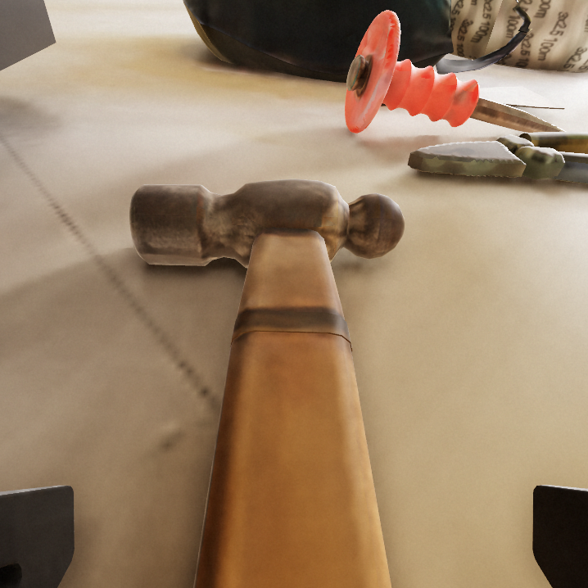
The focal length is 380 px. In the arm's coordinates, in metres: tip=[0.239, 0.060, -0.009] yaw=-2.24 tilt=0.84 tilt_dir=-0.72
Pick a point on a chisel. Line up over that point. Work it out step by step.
Chisel: pixel (415, 87)
Spot straight below the gripper: (296, 550)
Error right in the picture ≈ 0.092 m
Error up in the picture ≈ 0.293 m
Picture right, in the arm's axes = (cos(yaw), sin(yaw)) = (cos(-2.24), sin(-2.24)) = (-0.620, -0.784)
Picture up, in the arm's axes = (-sin(yaw), cos(yaw)) = (0.784, -0.620)
Move = error right * picture right + error up * picture up = 0.092 * (-0.620, -0.784) + 0.293 * (0.784, -0.620) = (0.173, -0.254) m
New position = tip + move = (0.239, 0.060) + (0.173, -0.254) = (0.412, -0.194) m
Length of the move = sqrt(0.173^2 + (-0.254)^2) = 0.307 m
Already lined up (within 0.02 m)? 0.307 >= 0.02, so no
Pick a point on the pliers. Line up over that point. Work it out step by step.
Pliers: pixel (581, 151)
Spot straight below the gripper: (296, 550)
Error right in the picture ≈ 0.210 m
Error up in the picture ≈ 0.252 m
Picture right, in the arm's axes = (cos(yaw), sin(yaw)) = (cos(-2.24), sin(-2.24)) = (-0.620, -0.784)
Picture up, in the arm's axes = (-sin(yaw), cos(yaw)) = (0.784, -0.620)
Move = error right * picture right + error up * picture up = 0.210 * (-0.620, -0.784) + 0.252 * (0.784, -0.620) = (0.067, -0.321) m
New position = tip + move = (0.239, 0.060) + (0.067, -0.321) = (0.306, -0.261) m
Length of the move = sqrt(0.067^2 + (-0.321)^2) = 0.328 m
Already lined up (within 0.02 m)? 0.328 >= 0.02, so no
